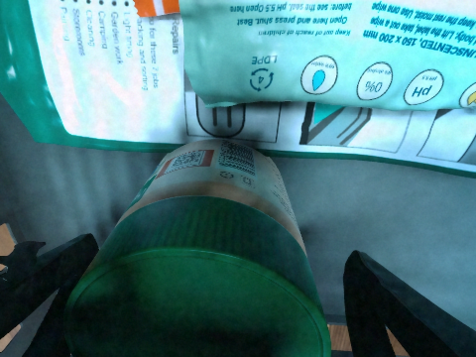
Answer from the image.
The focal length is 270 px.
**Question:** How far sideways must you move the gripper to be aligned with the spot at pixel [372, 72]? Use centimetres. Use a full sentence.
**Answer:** The left/right displacement of the spot at pixel [372, 72] relative to the tool tip is 4.5 cm to the right.

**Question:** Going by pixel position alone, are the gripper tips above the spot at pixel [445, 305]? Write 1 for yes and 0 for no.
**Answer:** 1.

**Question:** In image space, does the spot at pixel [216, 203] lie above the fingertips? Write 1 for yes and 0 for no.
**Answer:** 1.

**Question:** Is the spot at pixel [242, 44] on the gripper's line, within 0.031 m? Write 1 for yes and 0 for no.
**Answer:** 0

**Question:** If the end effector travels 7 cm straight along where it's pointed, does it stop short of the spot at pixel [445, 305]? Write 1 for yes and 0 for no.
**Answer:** 0

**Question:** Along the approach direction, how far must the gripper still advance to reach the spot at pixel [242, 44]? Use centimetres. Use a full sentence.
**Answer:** In the pointing direction, the distance still to close between the jaws and the spot at pixel [242, 44] is 1.5 cm.

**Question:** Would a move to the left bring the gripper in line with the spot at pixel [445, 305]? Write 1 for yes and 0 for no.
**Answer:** 0

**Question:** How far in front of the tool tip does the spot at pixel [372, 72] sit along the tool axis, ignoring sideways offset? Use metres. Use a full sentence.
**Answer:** Moving straight along its axis, the tool tip reaches the level of the spot at pixel [372, 72] after 0.014 m.

